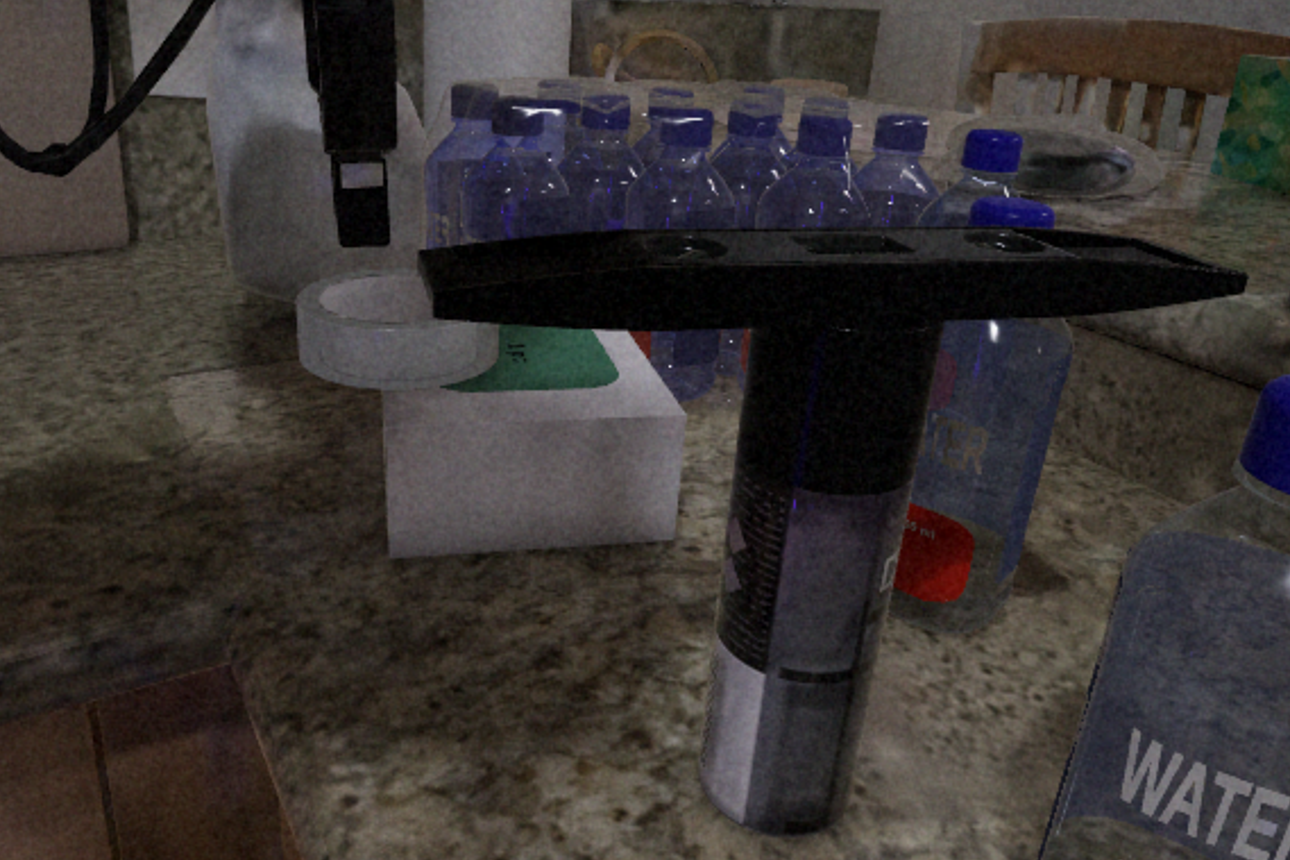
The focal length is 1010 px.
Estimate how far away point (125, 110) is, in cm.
25.6
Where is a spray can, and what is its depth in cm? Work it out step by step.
Position in the image: (812, 545)
Edge pixels: (712, 636), (877, 664)
Size in pixels = sqrt((877 - 712)^2 + (664 - 636)^2) = 167 px
Physical size: about 5.0 cm
Depth = focal length * physical size / size in pixels = 1010 * 5.0 / 167 = 30.2 cm
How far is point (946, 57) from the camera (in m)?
1.42
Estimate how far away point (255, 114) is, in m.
0.66
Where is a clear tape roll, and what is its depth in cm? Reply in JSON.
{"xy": [413, 350], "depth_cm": 46.1}
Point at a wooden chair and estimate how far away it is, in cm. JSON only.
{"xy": [1093, 51], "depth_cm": 103.7}
